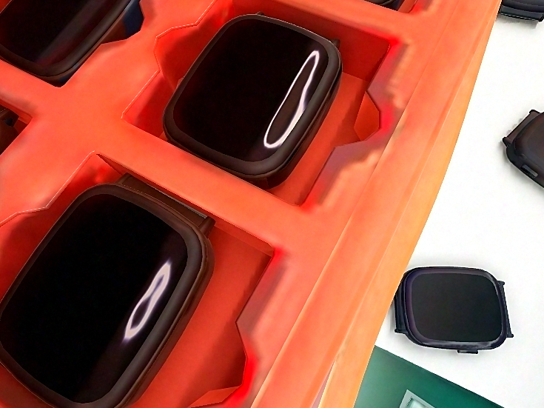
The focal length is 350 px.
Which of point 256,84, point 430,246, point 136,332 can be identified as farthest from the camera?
point 430,246

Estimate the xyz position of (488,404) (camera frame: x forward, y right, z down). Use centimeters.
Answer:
(18.1, 11.1, 10.3)

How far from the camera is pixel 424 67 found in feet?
0.301

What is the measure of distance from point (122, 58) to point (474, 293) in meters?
0.191

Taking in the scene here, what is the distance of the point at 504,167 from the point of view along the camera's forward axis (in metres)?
0.219

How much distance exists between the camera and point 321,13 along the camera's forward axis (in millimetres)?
101

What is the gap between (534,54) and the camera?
242 mm

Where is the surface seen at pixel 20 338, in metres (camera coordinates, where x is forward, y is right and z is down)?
(0.075, -0.057, 0.030)

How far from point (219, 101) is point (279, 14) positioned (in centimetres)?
3.7

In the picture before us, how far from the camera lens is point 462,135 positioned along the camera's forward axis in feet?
0.744

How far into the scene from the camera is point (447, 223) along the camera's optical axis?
21.0 centimetres

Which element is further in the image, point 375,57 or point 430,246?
point 430,246

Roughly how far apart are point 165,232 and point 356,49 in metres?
0.077

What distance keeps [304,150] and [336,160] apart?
1.6cm

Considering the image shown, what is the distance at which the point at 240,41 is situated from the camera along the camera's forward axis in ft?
0.333

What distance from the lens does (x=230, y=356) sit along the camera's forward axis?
3.38 inches

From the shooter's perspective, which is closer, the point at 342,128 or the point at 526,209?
the point at 342,128

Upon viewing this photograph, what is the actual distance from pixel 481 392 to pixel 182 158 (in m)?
0.195

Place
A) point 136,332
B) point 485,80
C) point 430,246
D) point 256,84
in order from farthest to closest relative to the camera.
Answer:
point 485,80
point 430,246
point 256,84
point 136,332

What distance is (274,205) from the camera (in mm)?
80

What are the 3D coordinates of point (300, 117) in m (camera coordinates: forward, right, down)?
(0.092, 0.007, -0.023)

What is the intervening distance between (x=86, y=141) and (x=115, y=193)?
0.65 inches

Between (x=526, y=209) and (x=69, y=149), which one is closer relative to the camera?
(x=69, y=149)
